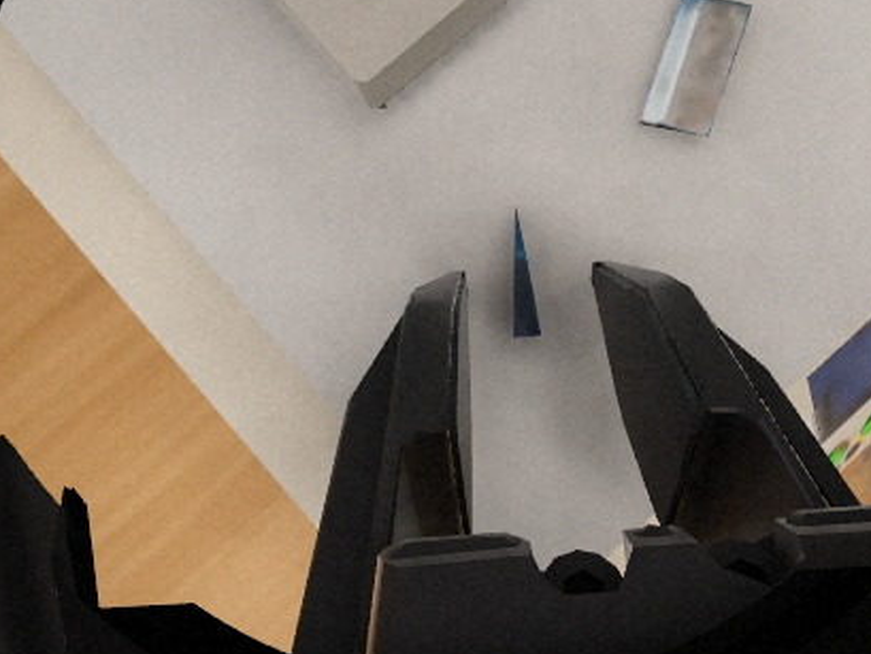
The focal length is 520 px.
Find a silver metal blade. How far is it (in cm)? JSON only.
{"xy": [684, 92], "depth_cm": 13.5}
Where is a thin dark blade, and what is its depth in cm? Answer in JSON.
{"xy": [522, 305], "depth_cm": 12.8}
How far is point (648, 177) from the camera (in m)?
0.14
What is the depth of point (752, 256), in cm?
13.6
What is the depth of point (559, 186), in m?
0.14
